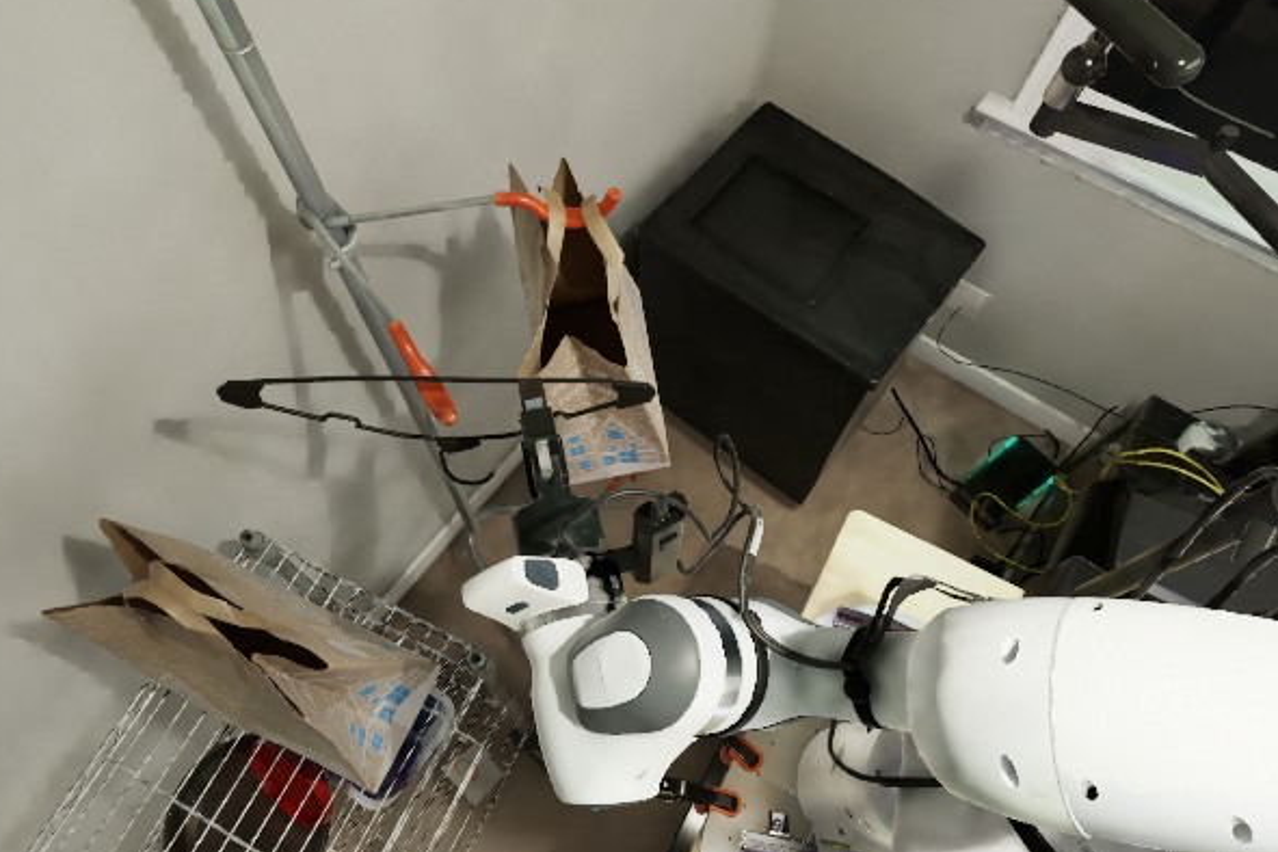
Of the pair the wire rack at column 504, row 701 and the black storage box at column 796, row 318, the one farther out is the black storage box.
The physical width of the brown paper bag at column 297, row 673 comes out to 6.8 inches.
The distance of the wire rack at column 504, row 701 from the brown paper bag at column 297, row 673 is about 23.2 inches.
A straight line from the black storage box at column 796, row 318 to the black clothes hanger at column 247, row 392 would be 46.5 inches long.
